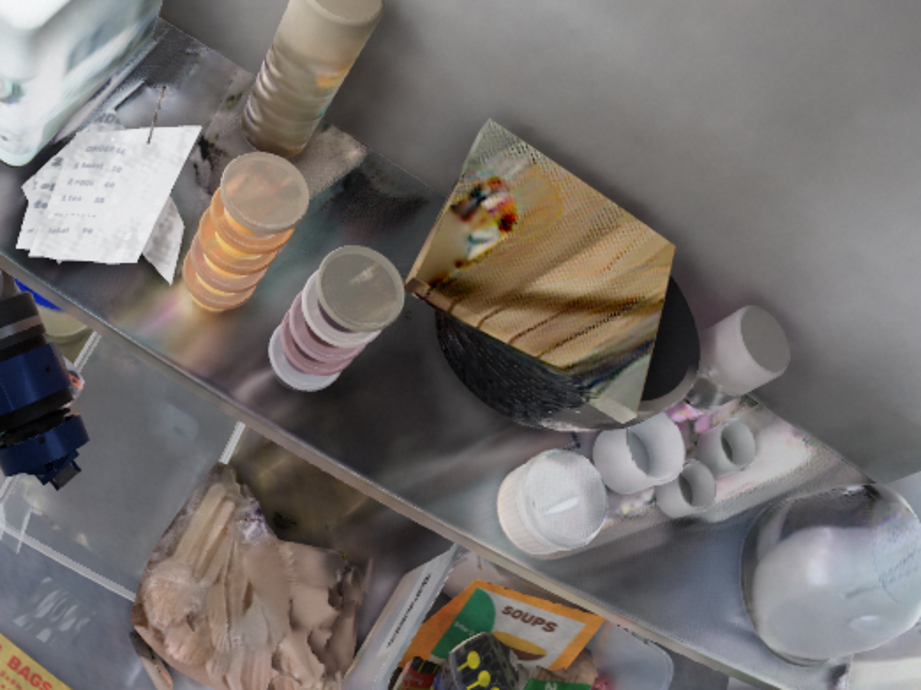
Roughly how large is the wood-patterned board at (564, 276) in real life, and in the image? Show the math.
True size ≈ 20.1 cm
Edge pixels: (444, 202), (656, 333)
Apparent size = √((656 - 444)² + (333 - 202)²) = 249 px
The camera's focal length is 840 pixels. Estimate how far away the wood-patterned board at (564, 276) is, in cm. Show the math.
Depth = focal length × true size / apparent size = 840 × 20.1 / 249 = 67.8 cm
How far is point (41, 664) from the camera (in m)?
0.73
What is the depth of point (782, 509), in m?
0.78
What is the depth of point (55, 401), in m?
0.47
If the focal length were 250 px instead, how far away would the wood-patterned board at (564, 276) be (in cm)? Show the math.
Depth = focal length × true size / apparent size = 250 × 20.1 / 249 = 20.2 cm
